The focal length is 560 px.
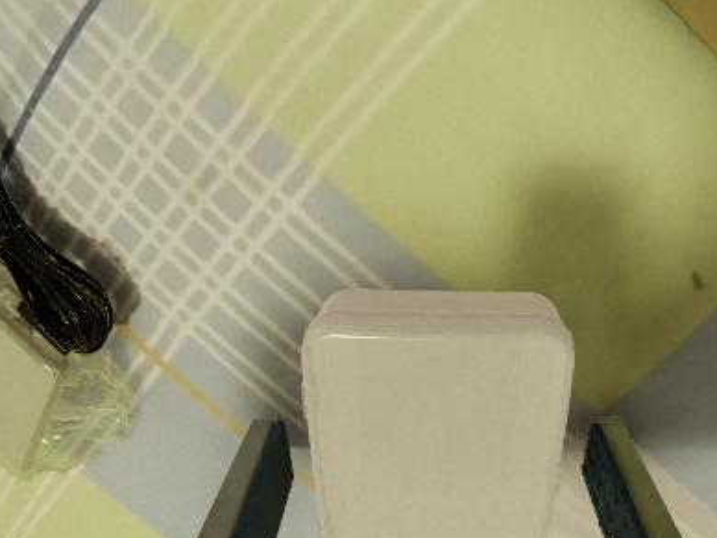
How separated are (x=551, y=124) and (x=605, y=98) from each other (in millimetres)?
14

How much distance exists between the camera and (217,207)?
13.7cm

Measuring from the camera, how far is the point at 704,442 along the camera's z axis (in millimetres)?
140

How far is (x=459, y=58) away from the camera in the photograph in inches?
4.56

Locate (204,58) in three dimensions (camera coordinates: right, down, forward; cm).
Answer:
(-3.8, -4.9, 12.4)

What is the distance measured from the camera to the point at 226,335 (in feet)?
0.493

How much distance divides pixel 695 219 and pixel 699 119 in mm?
25

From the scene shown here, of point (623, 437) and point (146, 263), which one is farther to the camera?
point (146, 263)

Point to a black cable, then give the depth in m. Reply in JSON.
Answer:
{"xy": [47, 311], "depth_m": 0.142}

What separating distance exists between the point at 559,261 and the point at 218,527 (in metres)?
0.098

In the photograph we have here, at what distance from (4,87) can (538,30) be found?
14.4 cm

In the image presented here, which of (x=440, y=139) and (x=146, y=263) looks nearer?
(x=440, y=139)

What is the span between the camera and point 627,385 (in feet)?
0.450

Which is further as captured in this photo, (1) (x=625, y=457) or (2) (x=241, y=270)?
(2) (x=241, y=270)

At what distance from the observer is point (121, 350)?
15.9 centimetres

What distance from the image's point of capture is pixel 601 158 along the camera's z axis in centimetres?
11.8

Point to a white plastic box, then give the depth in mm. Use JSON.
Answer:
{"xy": [433, 439], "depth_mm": 122}

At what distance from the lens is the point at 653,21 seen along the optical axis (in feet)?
0.344

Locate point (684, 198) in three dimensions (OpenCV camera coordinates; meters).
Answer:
(0.078, -0.015, 0.118)
